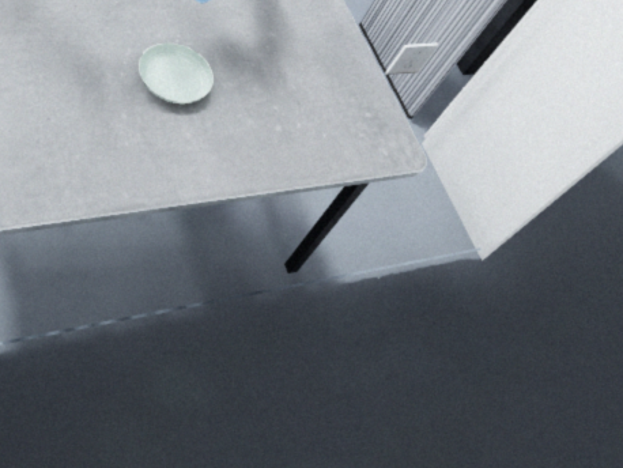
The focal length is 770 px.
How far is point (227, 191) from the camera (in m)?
1.871
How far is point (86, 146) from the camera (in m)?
1.818
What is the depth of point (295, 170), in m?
1.972
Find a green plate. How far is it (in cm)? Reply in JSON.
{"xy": [178, 67], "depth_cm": 203.6}
